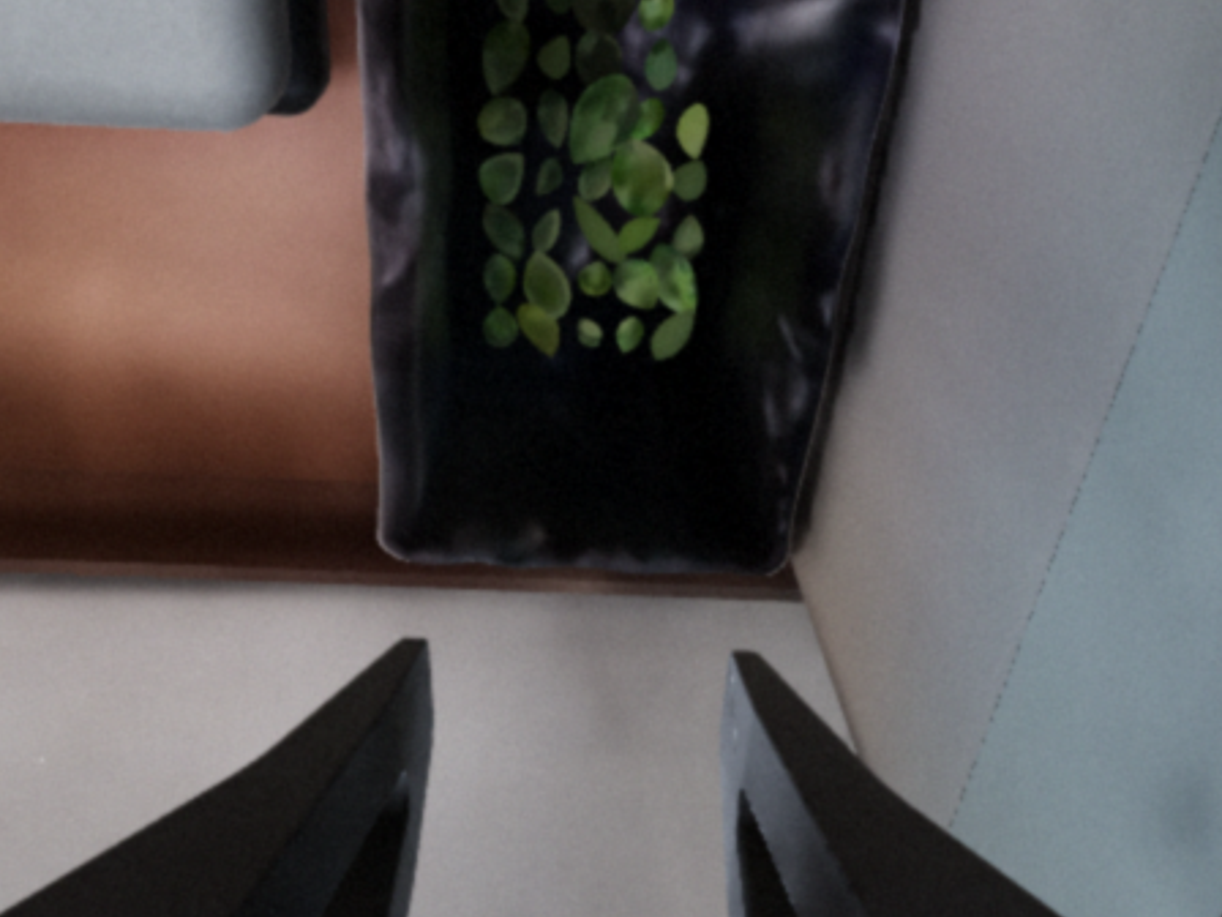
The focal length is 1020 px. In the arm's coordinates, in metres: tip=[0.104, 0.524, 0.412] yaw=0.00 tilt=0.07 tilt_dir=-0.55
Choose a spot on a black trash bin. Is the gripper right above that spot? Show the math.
Black trash bin: pixel (759, 345)
Where the gripper would land: (550, 25)
Gap right in the image ≈ 0.105 m
Gap up in the image ≈ -0.135 m
Image right, in the arm's axes = (cos(yaw), sin(yaw)) = (cos(0.00), sin(0.00)) = (1.000, 0.000)
Image up, in the arm's axes = (-sin(yaw), cos(yaw)) = (0.000, 1.000)
Move = gap right × image right + gap up × image up = 0.105 × (1.000, 0.000) + (-0.135) × (0.000, 1.000) = (0.105, -0.135) m
New position = tip + move = (0.104, 0.524) + (0.105, -0.135) = (0.209, 0.389) m
Length of the move = √(0.105² + (-0.135)²) = 0.171 m
Lined up (within 0.02 m)? 0.171 ≥ 0.02, so no
